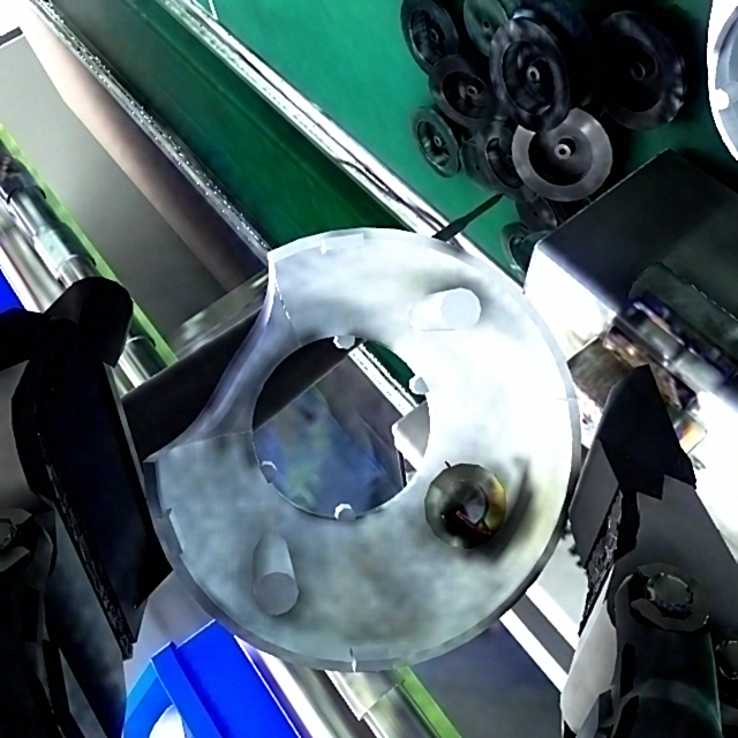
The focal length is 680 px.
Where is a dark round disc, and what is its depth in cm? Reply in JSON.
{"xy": [531, 53], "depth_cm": 25.3}
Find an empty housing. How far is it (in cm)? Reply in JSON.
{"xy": [311, 605], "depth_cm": 13.1}
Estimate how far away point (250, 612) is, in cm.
12.0
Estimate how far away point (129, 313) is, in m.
0.101
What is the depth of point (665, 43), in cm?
21.7
